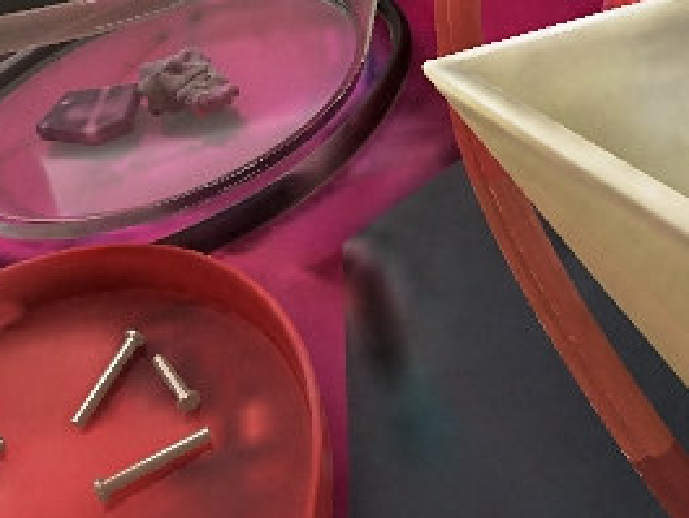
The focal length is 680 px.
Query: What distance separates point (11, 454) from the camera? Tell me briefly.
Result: 130 millimetres from the camera.
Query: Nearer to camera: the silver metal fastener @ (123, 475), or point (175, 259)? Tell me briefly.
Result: It's the silver metal fastener @ (123, 475).
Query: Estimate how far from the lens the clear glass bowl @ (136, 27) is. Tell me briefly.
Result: I'd say 122 millimetres.
